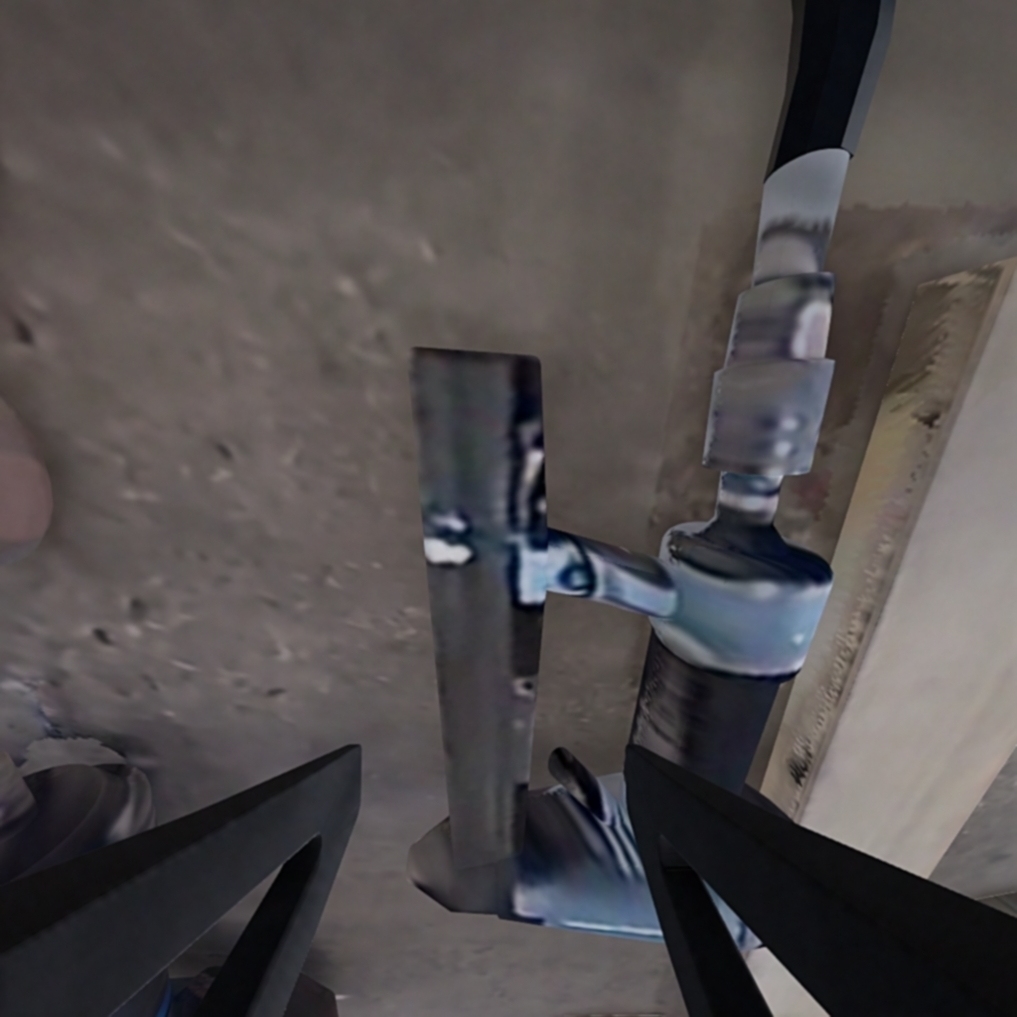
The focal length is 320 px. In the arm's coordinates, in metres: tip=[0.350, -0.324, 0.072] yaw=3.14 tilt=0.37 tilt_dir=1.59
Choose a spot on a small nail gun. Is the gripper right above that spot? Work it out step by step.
Small nail gun: at (496, 855)
Spot straight below the gripper: (496, 677)
Offset right in the image ≈ -0.002 m
Offset up in the image ≈ -0.082 m
Image right, in the arm's axes = (cos(yaw), sin(yaw)) = (cos(3.14), sin(3.14)) = (-1.000, 0.002)
Image up, in the arm's axes = (-sin(yaw), cos(yaw)) = (-0.002, -1.000)
Move = offset right × image right + offset up × image up = -0.002 × (-1.000, 0.002) + (-0.082) × (-0.002, -1.000) = (0.002, 0.082) m
New position = tip + move = (0.350, -0.324) + (0.002, 0.082) = (0.352, -0.242) m
Length of the move = √(0.002² + 0.082²) = 0.082 m
Lined up (within 0.02 m)? 0.082 ≥ 0.02, so no
